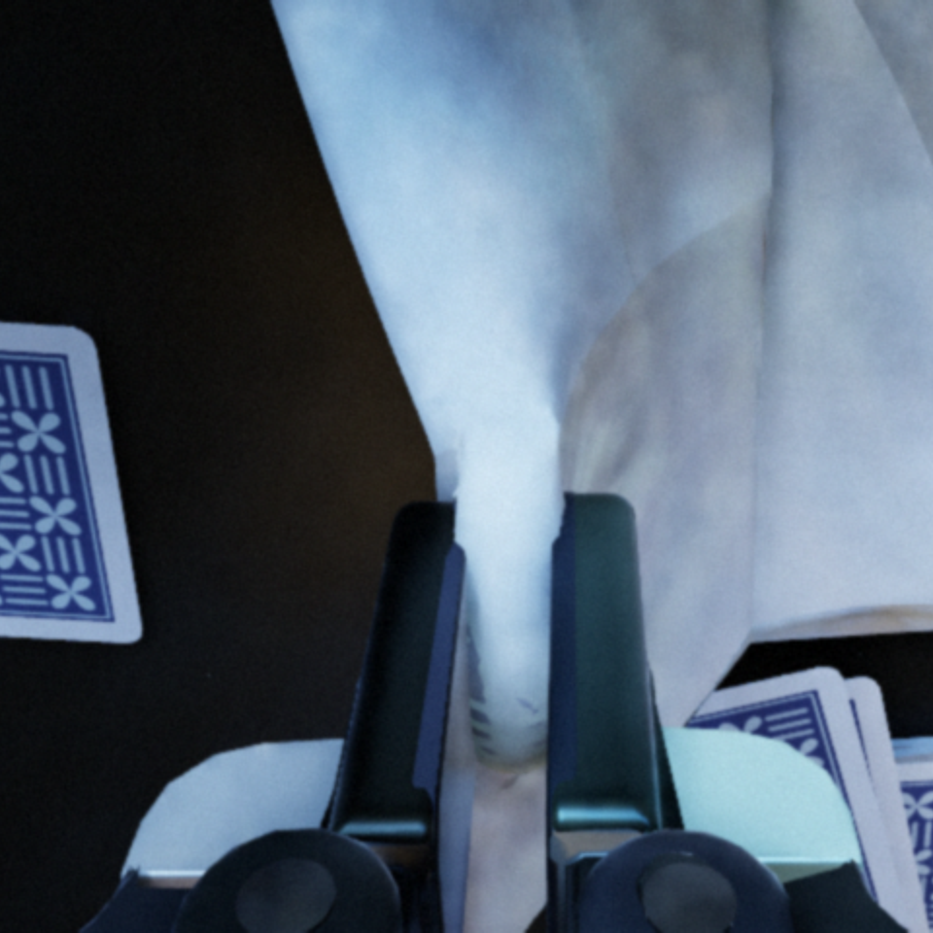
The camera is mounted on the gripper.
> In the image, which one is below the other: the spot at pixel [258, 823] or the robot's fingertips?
the spot at pixel [258, 823]
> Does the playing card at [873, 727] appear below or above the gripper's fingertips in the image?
below
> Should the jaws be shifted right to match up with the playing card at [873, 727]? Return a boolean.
true
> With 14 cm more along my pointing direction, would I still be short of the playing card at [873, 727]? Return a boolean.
false
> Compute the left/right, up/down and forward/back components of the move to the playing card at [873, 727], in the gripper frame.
right 6.0 cm, down 8.6 cm, forward 7.2 cm
